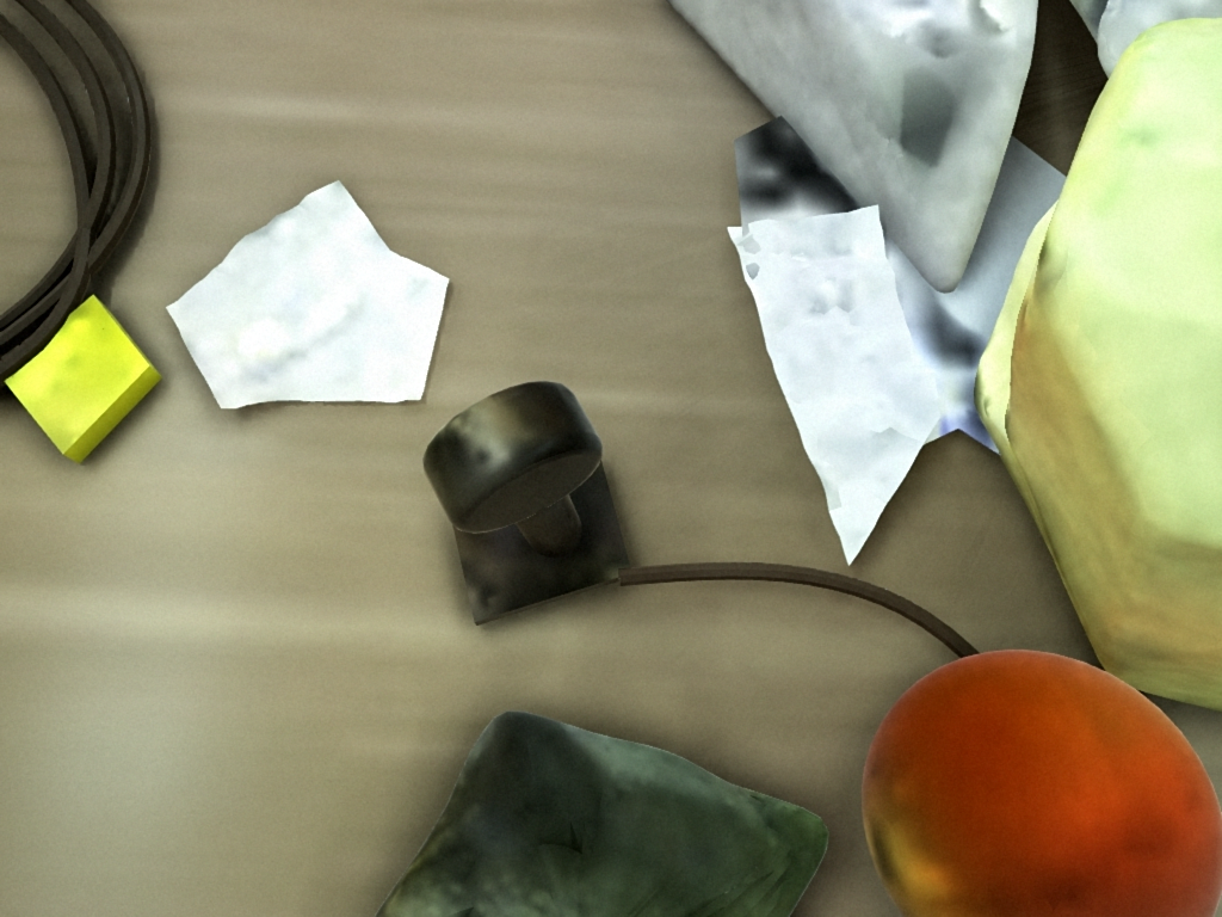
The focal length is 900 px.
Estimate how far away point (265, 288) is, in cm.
27.9
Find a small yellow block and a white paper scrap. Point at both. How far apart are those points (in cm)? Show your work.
Small yellow block: at (102, 362), depth: about 26.1 cm
White paper scrap: at (300, 315), depth: about 27.7 cm
Offset in the image plane: about 5.4 cm
Depth offset = 27.7 - 26.1 = 1.6 cm
Distance = sqrt(offset in the image plane^2 + depth offset^2) = sqrt(5.4^2 + 1.6^2) = 5.6 cm
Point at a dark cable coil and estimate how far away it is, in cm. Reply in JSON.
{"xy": [62, 284], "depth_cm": 26.8}
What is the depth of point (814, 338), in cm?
27.0
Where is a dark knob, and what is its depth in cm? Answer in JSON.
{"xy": [556, 491], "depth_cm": 20.4}
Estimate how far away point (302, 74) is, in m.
0.306
